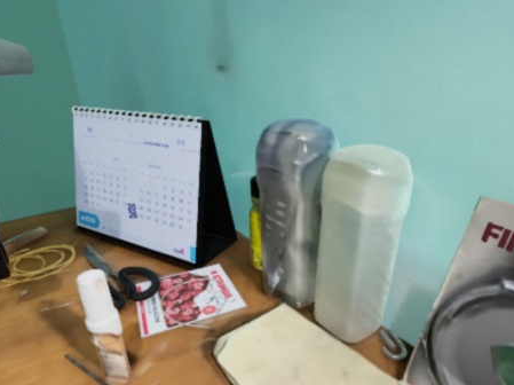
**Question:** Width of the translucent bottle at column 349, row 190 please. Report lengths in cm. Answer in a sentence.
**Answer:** I'd estimate 6.6 cm.

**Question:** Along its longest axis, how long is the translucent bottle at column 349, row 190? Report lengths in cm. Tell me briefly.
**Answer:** About 17.4 cm.

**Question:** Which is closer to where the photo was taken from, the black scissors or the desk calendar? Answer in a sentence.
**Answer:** That would be the black scissors.

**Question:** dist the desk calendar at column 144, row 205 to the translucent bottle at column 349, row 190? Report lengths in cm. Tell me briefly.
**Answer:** Around 30.4 cm, point to point.

